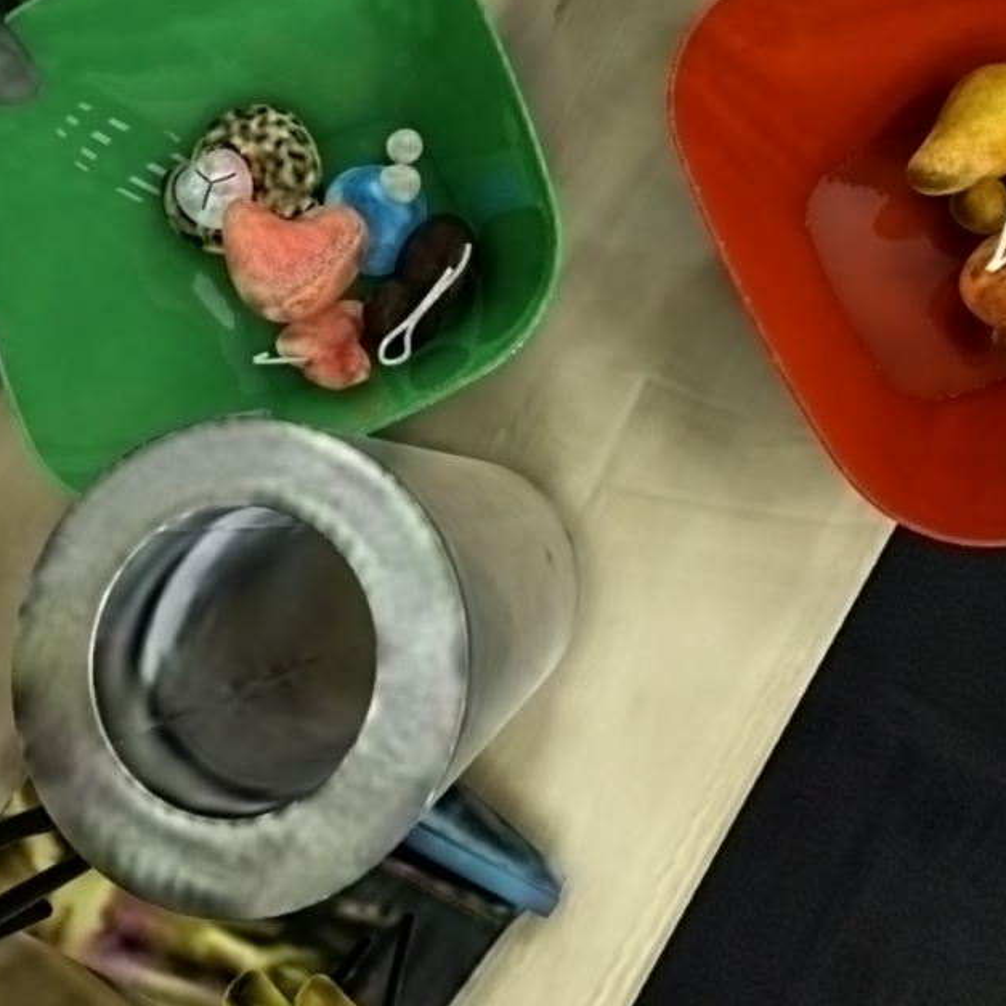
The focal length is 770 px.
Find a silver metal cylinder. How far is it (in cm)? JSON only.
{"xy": [270, 586], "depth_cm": 23.4}
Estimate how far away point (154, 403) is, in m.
0.30
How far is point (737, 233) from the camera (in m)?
0.26
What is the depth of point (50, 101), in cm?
29.7
